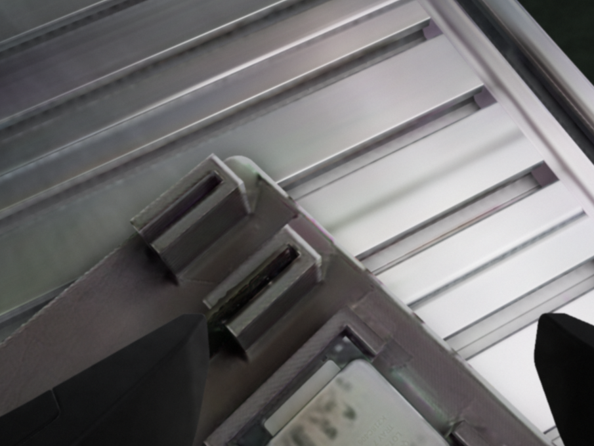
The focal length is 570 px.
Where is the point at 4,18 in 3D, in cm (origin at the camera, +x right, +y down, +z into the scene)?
(-13.0, -9.1, 25.9)

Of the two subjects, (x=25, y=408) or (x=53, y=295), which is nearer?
(x=25, y=408)

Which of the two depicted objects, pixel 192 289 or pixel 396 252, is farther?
pixel 396 252

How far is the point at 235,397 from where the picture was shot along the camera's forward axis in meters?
0.182

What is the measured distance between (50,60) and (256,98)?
0.301ft

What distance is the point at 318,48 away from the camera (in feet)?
0.802

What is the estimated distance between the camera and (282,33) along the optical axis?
0.248m

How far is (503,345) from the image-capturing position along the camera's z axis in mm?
191

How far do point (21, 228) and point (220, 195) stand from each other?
0.087m

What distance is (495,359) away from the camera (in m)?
0.189

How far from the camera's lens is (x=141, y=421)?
7.4cm

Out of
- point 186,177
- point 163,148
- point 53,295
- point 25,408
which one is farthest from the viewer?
point 163,148

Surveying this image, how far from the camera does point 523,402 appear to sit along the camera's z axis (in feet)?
0.603

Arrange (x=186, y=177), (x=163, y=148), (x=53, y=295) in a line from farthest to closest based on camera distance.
(x=163, y=148) > (x=53, y=295) > (x=186, y=177)

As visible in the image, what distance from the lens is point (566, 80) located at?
9.14 inches

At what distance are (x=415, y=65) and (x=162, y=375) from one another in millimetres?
193

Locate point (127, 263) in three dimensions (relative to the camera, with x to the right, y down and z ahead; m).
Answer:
(-0.059, 0.014, 0.201)

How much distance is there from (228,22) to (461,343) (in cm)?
16.5

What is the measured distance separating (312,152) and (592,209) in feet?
0.347

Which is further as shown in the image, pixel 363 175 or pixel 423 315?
pixel 363 175

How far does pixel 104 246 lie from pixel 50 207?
39mm

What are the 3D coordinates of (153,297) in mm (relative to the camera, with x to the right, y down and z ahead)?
(-49, 26, 196)

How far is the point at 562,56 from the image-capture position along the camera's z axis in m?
0.237
